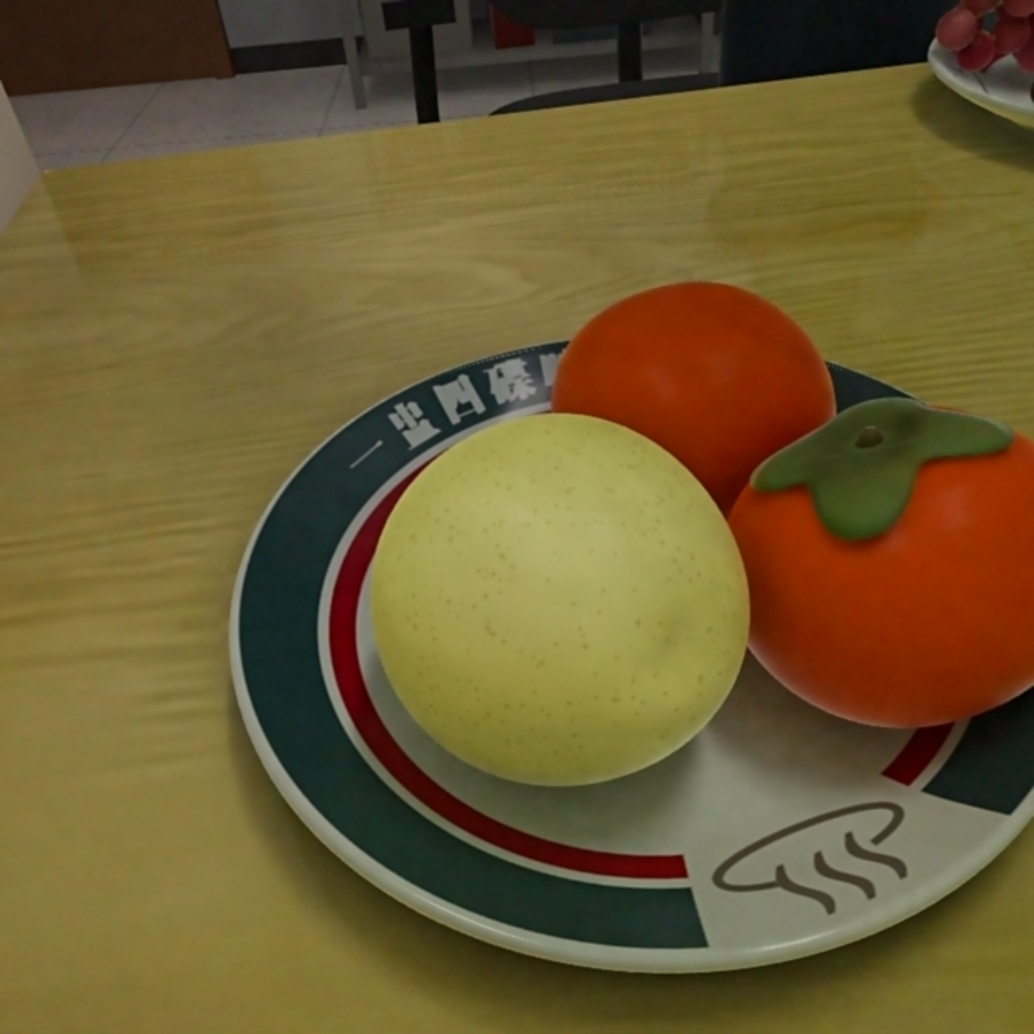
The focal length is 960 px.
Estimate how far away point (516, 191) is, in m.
0.459
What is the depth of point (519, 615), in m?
0.161
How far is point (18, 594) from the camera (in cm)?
27.6
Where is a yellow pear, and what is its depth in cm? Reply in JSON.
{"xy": [524, 614], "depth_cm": 16.1}
